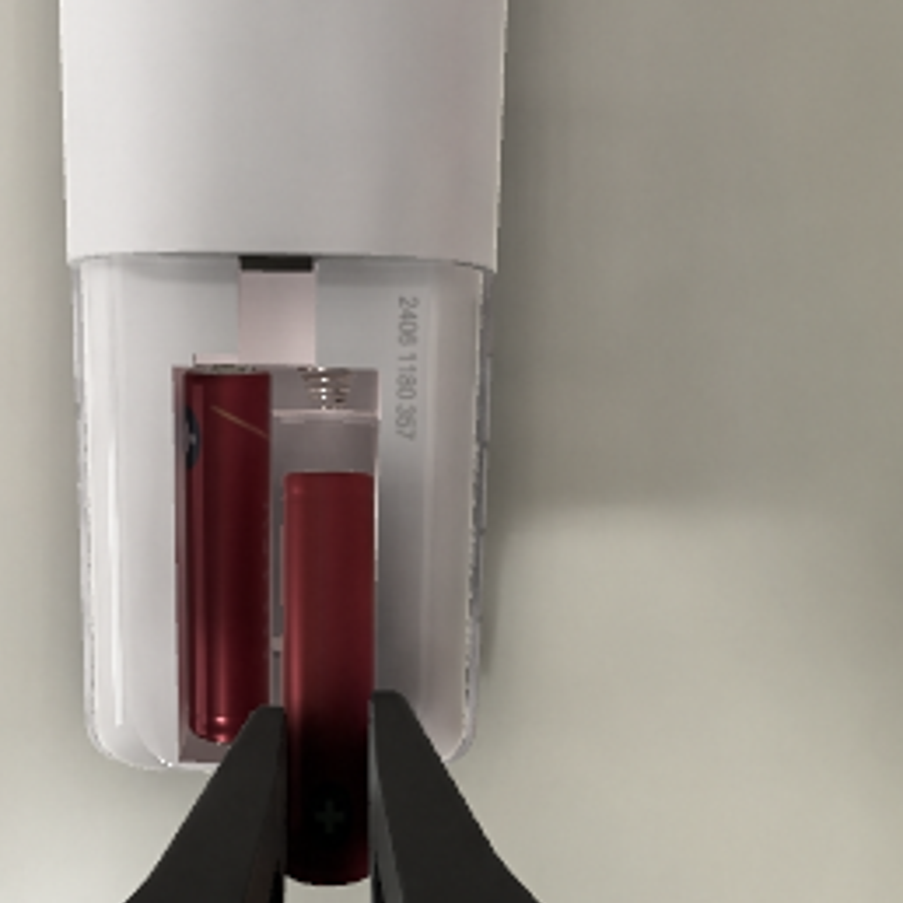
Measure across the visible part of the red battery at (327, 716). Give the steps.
Actual size ≈ 4.2 cm
Edge pixels: (327, 469), (327, 885)
Apparent size = 885 - 469 = 416 px
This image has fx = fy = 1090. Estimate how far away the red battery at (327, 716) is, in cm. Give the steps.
Distance = focal length · actual size / apparent size = 1090 · 4.2 / 416 = 11.0 cm
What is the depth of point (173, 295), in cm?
11.6
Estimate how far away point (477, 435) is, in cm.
12.9
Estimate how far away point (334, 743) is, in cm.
11.2
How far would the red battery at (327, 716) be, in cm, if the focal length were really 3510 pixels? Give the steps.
Distance = focal length · actual size / apparent size = 3510 · 4.2 / 416 = 35.4 cm
